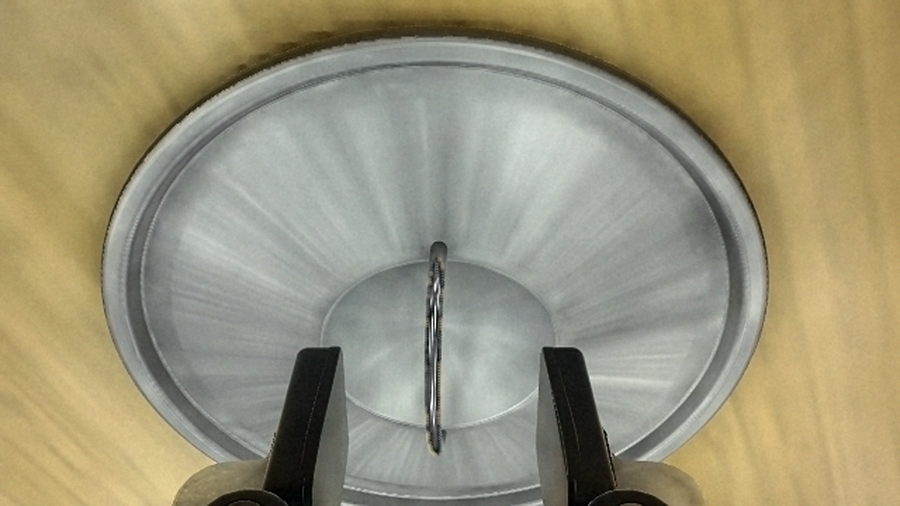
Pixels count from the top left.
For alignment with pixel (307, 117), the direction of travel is left.
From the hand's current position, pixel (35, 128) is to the left.
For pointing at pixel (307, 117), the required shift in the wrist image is up.
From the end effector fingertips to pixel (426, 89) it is 5.1 cm.
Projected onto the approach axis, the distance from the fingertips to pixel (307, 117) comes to 0.8 cm.
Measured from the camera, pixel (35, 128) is 14.5 cm away.
